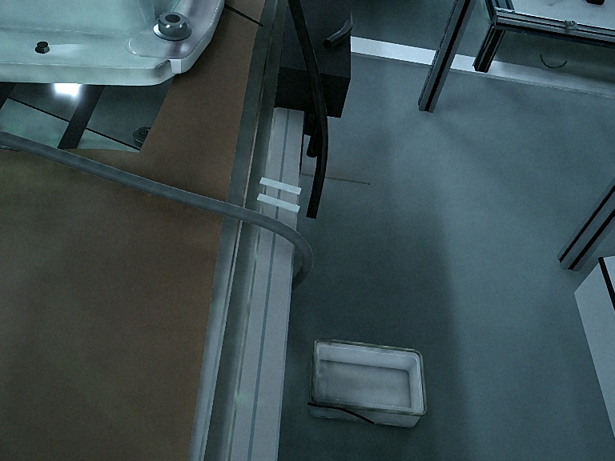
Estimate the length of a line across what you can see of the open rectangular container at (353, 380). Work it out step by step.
Actual size ≈ 19.1 cm
Endpoints: (310, 375), (426, 390)
Size in pixels = sqrt((426 - 310)^2 + (390 - 375)^2) = 117 px
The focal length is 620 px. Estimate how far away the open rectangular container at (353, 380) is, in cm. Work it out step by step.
Depth = focal length * actual size / size in pixels = 620 * 19.1 / 117 = 101.2 cm
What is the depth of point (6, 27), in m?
0.26
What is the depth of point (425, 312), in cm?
117.9
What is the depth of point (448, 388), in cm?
107.9
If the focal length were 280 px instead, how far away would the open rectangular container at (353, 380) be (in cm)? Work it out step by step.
Depth = focal length * actual size / size in pixels = 280 * 19.1 / 117 = 45.7 cm
